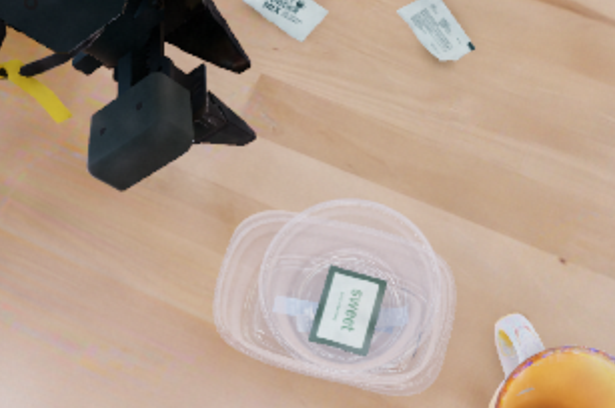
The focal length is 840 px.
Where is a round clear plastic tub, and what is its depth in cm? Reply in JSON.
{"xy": [331, 227], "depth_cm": 52.3}
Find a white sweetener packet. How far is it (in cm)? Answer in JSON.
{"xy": [437, 43], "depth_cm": 62.3}
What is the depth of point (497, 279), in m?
0.572
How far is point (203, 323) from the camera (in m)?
0.576
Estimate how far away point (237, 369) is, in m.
0.565
